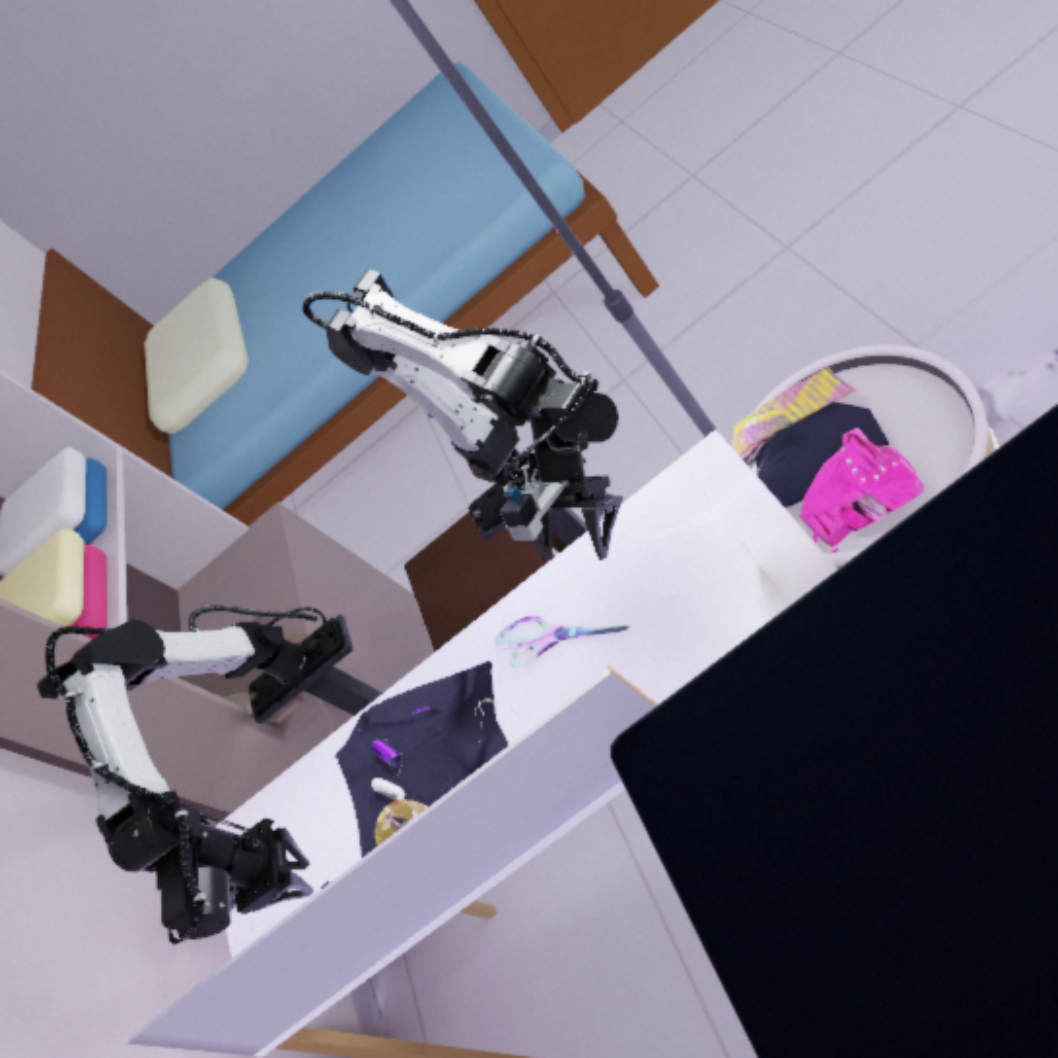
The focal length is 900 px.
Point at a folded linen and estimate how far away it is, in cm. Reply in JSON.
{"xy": [98, 559], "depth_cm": 172.6}
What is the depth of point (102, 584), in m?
1.685
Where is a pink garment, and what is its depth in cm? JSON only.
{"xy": [860, 483], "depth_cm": 131.2}
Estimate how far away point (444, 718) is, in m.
1.304
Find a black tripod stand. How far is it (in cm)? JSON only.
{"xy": [636, 335], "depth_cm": 145.1}
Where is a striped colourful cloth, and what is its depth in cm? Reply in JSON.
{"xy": [802, 403], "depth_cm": 143.7}
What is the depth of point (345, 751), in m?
1.374
